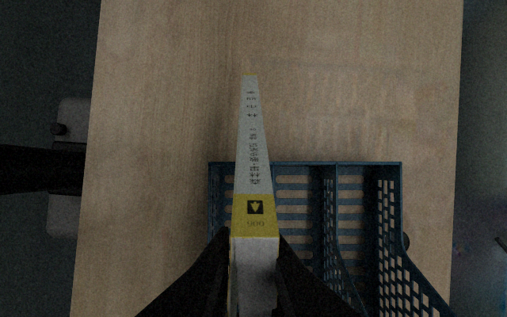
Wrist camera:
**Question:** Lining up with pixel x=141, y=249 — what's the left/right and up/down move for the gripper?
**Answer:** Left: 174 mm, down: 256 mm

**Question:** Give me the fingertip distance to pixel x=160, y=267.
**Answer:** 393 mm

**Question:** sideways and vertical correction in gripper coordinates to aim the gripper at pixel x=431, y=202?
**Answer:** Right: 292 mm, down: 188 mm

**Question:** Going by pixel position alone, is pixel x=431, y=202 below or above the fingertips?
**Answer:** Above

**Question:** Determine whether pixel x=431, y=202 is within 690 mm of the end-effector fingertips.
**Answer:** Yes

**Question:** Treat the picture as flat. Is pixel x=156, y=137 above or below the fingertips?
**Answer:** Above

